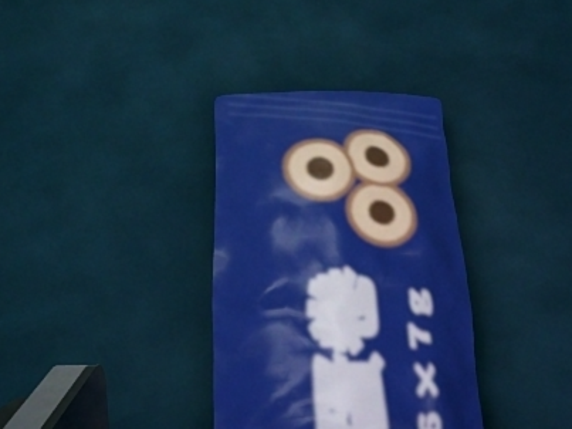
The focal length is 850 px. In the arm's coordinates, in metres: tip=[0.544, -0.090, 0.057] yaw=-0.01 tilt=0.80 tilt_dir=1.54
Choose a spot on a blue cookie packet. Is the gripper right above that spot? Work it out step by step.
Blue cookie packet: at (355, 351)
Going straight down, the gripper lands: below the picture
Offset right in the picture ≈ 0.001 m
Offset up in the picture ≈ 0.023 m
Picture right, in the arm's axes = (cos(yaw), sin(yaw)) = (cos(-0.01), sin(-0.01)) = (1.000, -0.010)
Picture up, in the arm's axes = (-sin(yaw), cos(yaw)) = (0.010, 1.000)
Move = offset right · picture right + offset up · picture up = 0.001 · (1.000, -0.010) + 0.023 · (0.010, 1.000) = (0.001, 0.023) m
New position = tip + move = (0.544, -0.090) + (0.001, 0.023) = (0.545, -0.067) m
Distance to move = √(0.001² + 0.023²) = 0.023 m
Lined up (within 0.02 m)? 0.023 ≥ 0.02, so no
